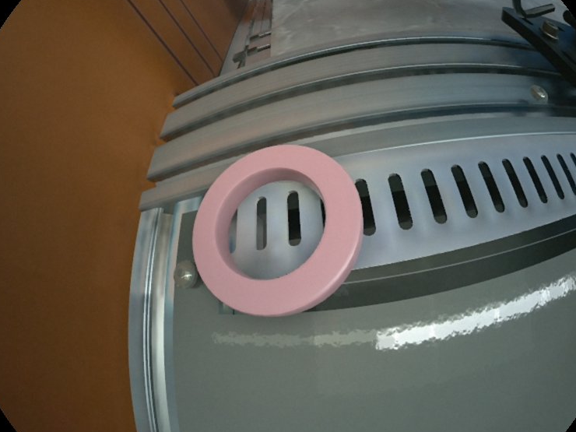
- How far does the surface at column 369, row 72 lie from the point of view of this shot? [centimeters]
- 9.3 cm.
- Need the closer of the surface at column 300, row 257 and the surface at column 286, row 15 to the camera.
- The surface at column 300, row 257.
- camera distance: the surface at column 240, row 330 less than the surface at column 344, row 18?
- Yes.
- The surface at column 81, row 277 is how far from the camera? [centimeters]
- 6.8 cm.
